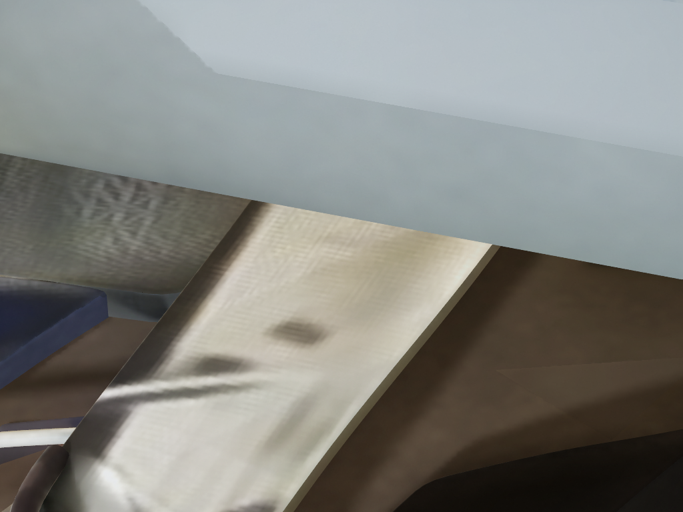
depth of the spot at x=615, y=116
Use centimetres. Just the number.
29.9
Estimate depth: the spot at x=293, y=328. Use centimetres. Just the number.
39.6
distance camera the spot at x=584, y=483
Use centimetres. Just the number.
38.3
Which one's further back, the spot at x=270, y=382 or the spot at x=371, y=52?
spot at x=270, y=382
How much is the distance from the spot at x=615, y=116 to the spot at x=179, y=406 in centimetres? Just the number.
12.3
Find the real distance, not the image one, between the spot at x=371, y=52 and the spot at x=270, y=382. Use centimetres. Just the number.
10.3
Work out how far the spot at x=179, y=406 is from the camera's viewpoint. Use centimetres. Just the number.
38.5
